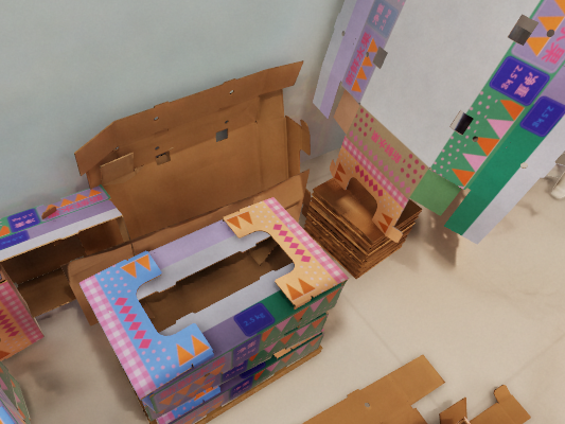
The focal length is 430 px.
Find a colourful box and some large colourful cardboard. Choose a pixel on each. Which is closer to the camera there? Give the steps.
Colourful box: at (210, 275), depth ≈ 89.7 cm
Large colourful cardboard: at (546, 113), depth ≈ 74.4 cm
Comparison: 74.4 < 89.7
Closer to the camera: large colourful cardboard
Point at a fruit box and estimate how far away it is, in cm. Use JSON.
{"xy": [277, 361], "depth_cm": 91.8}
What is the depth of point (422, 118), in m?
0.896
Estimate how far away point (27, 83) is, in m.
0.810
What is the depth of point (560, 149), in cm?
76.4
